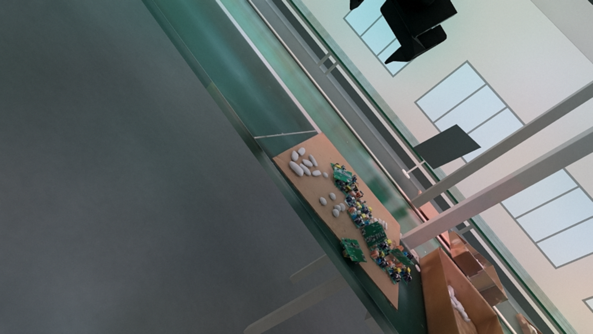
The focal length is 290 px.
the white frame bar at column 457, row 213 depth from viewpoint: 745 millimeters
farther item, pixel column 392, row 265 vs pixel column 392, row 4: pixel column 392, row 265
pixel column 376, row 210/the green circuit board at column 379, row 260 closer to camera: the green circuit board at column 379, row 260
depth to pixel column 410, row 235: 802 millimeters
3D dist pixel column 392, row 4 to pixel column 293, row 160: 357 millimeters
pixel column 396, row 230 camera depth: 831 millimeters
